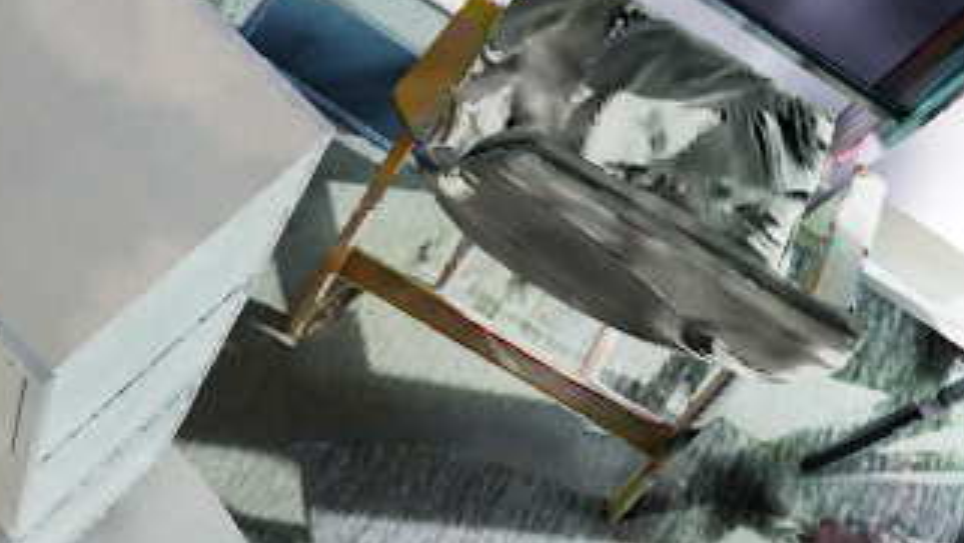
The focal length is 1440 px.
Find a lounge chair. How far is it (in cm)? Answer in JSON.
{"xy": [575, 199], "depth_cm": 169.4}
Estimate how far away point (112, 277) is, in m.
0.849
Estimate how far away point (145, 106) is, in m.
0.891
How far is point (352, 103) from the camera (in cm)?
276.9
